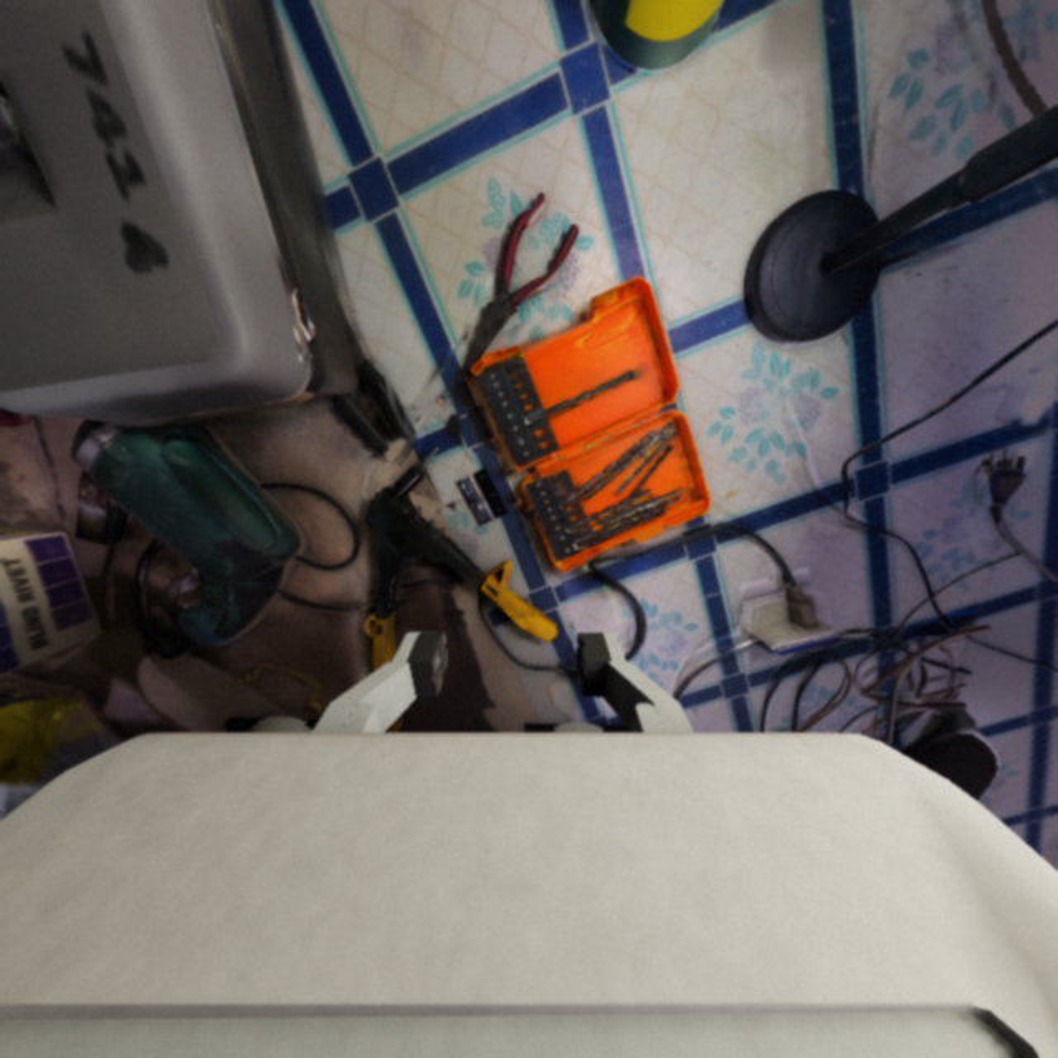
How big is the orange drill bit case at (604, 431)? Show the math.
True size ≈ 25.6 cm
Opposite edges: (563, 334), (649, 537)
Apparent size = √((649 - 563)² + (537 - 334)²) = 220 px
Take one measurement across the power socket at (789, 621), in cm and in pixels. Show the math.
True size ≈ 8.1 cm
Opposite edges: (782, 592), (796, 651)
Apparent size = √((796 - 782)² + (651 - 592)²) = 61 px
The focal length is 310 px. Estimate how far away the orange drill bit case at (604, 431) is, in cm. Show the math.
Depth = focal length × true size / apparent size = 310 × 25.6 / 220 = 36.1 cm
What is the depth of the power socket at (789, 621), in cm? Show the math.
Depth = focal length × true size / apparent size = 310 × 8.1 / 61 = 41.2 cm
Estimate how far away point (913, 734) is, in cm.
48.0
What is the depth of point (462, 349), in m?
0.345
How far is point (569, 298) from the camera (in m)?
0.333
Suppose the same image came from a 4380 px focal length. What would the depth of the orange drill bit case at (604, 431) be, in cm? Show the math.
Depth = focal length × true size / apparent size = 4380 × 25.6 / 220 = 509.7 cm
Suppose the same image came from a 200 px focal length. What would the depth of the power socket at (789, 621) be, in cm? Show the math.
Depth = focal length × true size / apparent size = 200 × 8.1 / 61 = 26.6 cm
